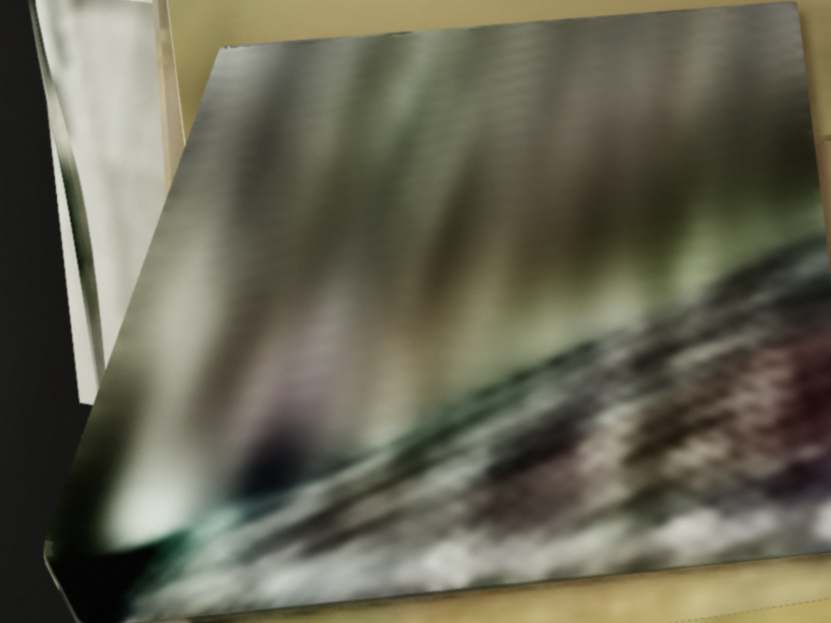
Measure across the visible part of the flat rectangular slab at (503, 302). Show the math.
Real span ≈ 26.1 cm
Opposite edges: (114, 344), (829, 267)
Span in the image = √((829 - 114)² + (344 - 267)²) = 719 px
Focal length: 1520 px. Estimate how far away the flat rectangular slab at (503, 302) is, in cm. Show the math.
Distance from the camera = focal length · real span / span in the image = 1520 · 26.1 / 719 = 55.2 cm
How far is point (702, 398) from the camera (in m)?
0.50
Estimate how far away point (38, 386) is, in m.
1.70
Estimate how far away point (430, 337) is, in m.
0.54
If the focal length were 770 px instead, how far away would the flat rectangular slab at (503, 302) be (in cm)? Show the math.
Distance from the camera = focal length · real span / span in the image = 770 · 26.1 / 719 = 28.0 cm
